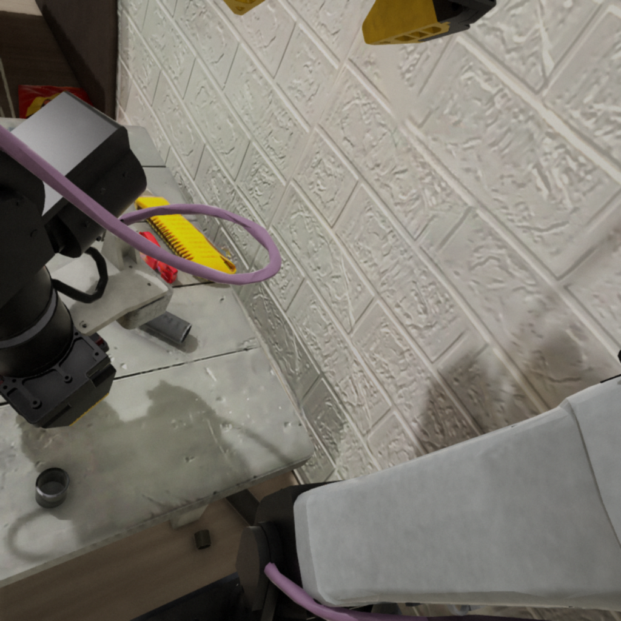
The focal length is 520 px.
Relative to the camera, the spot at pixel (38, 75) sits at a depth of 120.5 cm.
Relative to the camera, the spot at pixel (58, 80) sits at a depth of 122.3 cm.
Relative to the camera, the spot at pixel (267, 526) sits at a depth of 28.5 cm.
Relative to the camera, the spot at pixel (550, 601) sits at a depth of 14.3 cm.
